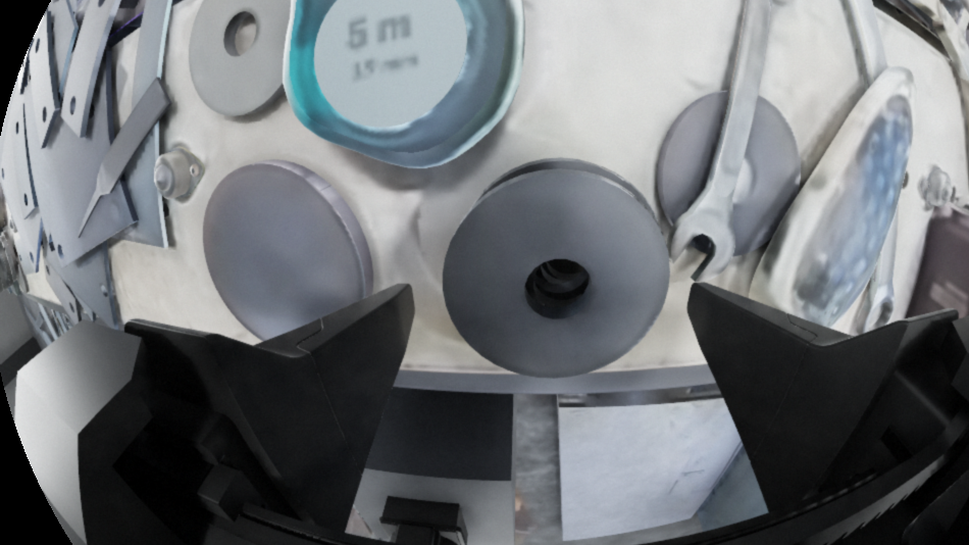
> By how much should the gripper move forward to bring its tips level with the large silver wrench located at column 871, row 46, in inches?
The large silver wrench located at column 871, row 46 is 1.4 in ahead.
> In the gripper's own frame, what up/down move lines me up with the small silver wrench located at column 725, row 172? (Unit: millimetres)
In the gripper's own frame, the vertical correction needed to align with the small silver wrench located at column 725, row 172 is 37 mm up.
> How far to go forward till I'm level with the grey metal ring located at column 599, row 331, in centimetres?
0.7 cm from the fingertips.
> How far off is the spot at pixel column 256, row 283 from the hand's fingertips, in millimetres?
approx 145 mm
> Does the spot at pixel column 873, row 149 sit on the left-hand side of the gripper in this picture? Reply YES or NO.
NO
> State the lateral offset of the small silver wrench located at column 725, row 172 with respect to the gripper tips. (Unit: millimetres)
Maybe 67 mm to the right.
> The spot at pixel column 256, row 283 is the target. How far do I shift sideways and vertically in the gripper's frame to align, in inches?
The in-plane displacement from the gripper axis to the spot at pixel column 256, row 283 amounts to 5.5 in to the left and 0.5 in down.
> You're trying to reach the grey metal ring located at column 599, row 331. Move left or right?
Should be right.
